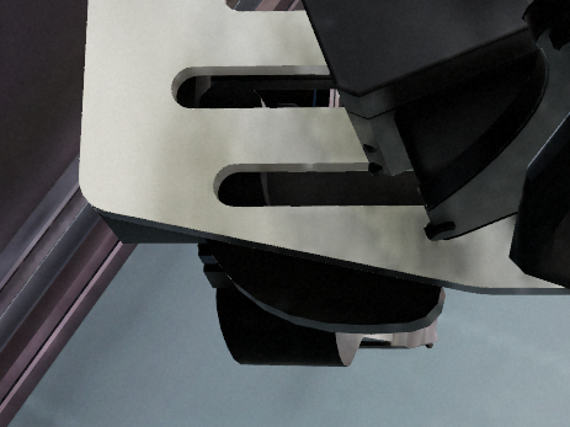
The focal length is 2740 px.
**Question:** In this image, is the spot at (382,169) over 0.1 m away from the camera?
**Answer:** yes

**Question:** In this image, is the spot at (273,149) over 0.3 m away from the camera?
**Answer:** yes

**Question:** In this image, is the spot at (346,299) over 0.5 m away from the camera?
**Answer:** no

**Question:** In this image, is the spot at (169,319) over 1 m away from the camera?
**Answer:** no

